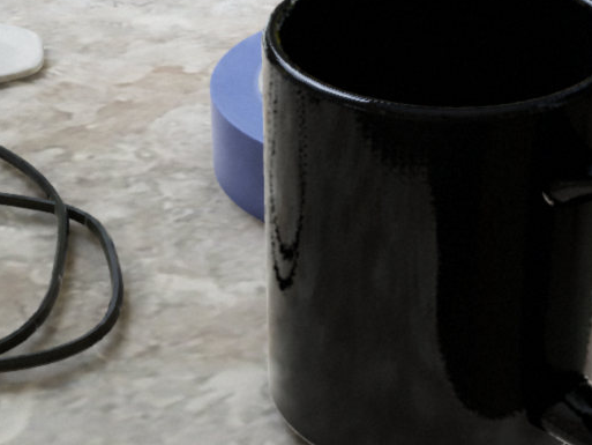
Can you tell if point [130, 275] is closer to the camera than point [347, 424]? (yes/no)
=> no
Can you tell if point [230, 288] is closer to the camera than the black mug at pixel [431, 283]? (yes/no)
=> no
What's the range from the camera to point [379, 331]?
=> 457 mm
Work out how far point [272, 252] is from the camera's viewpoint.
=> 477 mm
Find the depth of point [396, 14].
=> 500 mm
